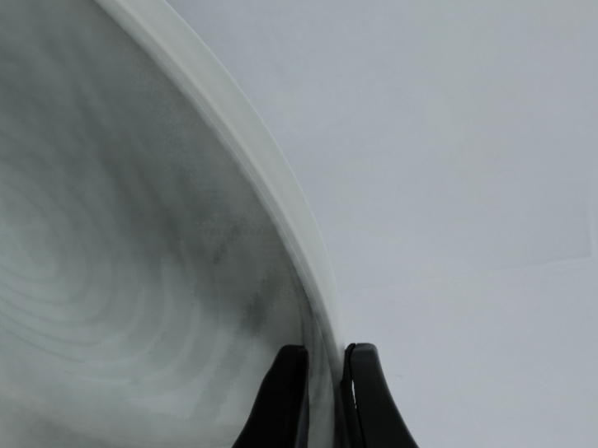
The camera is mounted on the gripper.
viewer distance to the spot at (x=484, y=30) ... 26 cm
more distant of the spot at (x=160, y=307) / the spot at (x=595, y=39) ... The spot at (x=595, y=39)
point-to-point distance the spot at (x=595, y=39)–the spot at (x=108, y=285) ... 19 cm
